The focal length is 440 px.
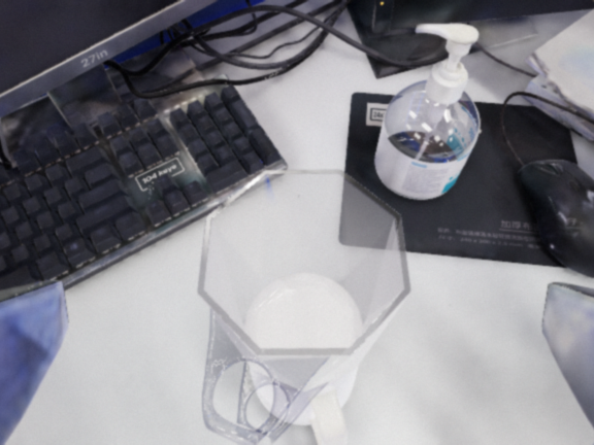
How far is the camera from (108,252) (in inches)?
15.58

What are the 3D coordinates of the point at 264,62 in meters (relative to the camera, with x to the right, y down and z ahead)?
(-0.040, -0.199, 0.549)

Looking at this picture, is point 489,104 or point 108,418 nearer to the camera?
point 108,418

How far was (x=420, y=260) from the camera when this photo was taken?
412mm

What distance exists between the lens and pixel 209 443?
0.338m

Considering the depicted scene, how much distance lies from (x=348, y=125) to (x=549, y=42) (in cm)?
23.5

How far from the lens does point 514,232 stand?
1.385 feet

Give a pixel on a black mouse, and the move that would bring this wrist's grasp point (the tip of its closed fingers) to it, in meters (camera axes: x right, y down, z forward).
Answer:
(562, 194), offset (0.239, -0.042, 0.317)

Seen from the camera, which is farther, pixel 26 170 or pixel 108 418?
pixel 26 170

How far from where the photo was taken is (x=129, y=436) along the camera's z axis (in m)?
0.342

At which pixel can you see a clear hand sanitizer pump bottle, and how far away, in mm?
[423, 155], 380 mm

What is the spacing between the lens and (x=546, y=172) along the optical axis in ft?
1.377

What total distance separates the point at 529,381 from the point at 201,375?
0.877ft

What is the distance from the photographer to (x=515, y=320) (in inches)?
15.04

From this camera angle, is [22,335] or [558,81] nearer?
[22,335]

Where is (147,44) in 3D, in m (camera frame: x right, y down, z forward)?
(-0.187, -0.223, 0.556)

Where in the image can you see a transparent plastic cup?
(289, 288)

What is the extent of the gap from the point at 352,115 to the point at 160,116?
0.208 metres

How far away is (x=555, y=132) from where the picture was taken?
1.587 feet

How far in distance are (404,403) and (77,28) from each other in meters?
0.380
